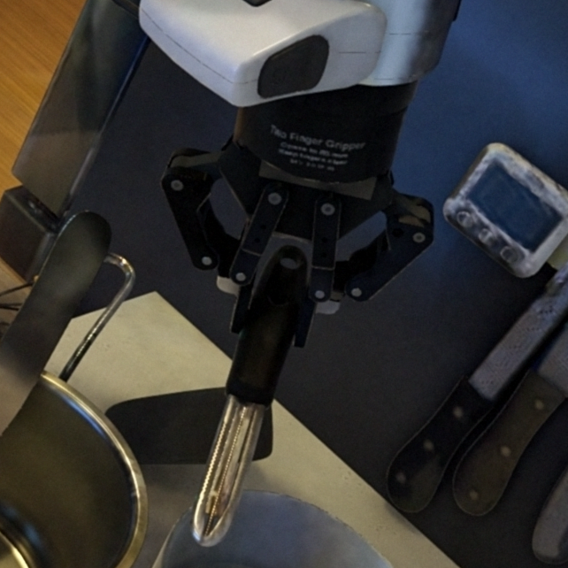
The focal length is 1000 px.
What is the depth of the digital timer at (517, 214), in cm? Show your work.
True size ≈ 7.9 cm
Opposite edges: (464, 174), (557, 245)
Size in pixels = √((557 - 464)² + (245 - 174)²) = 117 px
Distance = focal length · true size / size in pixels = 1000 · 7.9 / 117 = 67.5 cm
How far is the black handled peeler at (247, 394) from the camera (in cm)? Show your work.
True size ≈ 2.6 cm
Opposite edges: (224, 387), (272, 402)
Size in pixels = √((272 - 224)² + (402 - 387)²) = 50 px
Distance = focal length · true size / size in pixels = 1000 · 2.6 / 50 = 52.0 cm
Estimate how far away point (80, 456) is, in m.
0.545
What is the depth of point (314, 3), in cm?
37.5
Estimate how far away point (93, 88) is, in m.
0.889
